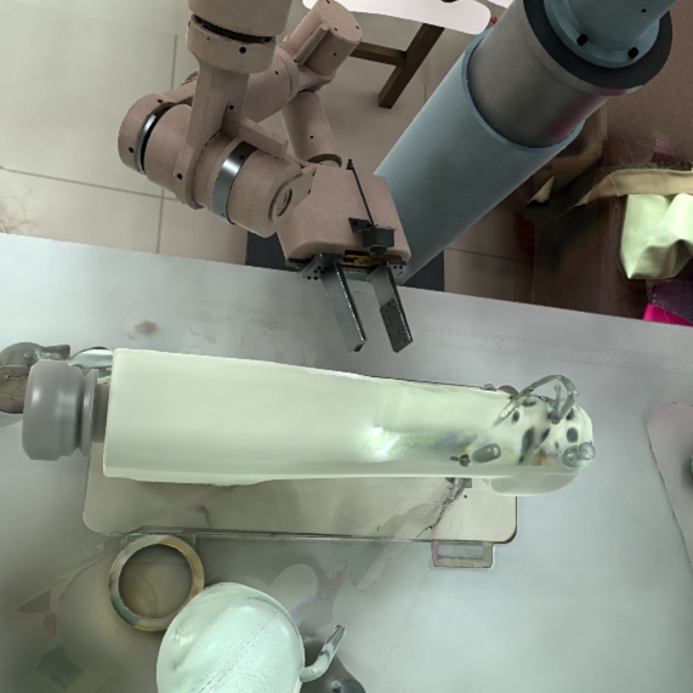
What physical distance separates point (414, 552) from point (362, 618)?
9.2 centimetres

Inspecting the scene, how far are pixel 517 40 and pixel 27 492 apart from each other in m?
0.693

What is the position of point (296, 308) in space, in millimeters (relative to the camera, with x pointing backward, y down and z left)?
(-902, -43, 57)

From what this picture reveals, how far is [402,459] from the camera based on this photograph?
673 millimetres

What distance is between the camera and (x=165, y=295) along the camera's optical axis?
862mm

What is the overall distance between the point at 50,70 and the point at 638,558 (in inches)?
57.85

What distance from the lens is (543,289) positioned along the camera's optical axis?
5.957 feet

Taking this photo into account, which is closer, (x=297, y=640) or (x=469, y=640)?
(x=297, y=640)

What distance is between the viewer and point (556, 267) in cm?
175.5

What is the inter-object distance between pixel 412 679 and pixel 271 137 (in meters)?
0.584

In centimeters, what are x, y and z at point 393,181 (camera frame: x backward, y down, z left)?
(-120.0, -25.0, -7.2)

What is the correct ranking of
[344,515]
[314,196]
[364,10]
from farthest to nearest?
[364,10] > [344,515] > [314,196]

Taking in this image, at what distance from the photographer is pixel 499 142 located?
0.967 metres

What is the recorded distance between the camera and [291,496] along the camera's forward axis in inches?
33.51

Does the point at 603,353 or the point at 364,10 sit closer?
the point at 603,353

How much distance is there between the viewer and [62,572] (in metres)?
0.772

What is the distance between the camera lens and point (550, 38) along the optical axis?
818mm
